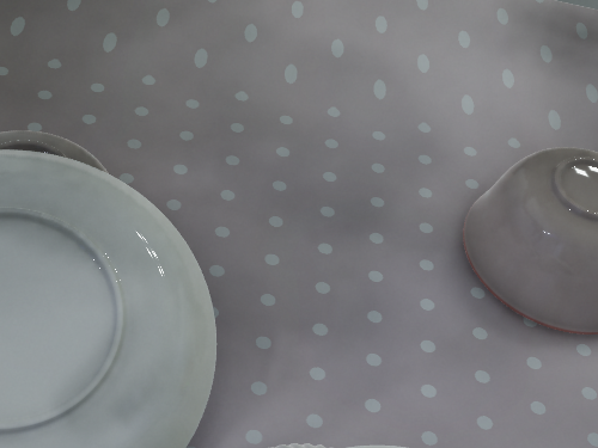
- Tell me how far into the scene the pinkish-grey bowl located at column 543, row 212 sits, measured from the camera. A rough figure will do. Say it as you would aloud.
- Twenty-eight inches.
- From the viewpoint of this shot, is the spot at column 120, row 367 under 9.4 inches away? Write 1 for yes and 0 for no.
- 0
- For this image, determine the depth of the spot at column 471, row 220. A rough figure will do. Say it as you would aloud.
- Thirty inches.
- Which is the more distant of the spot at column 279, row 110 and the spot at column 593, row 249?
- The spot at column 279, row 110.
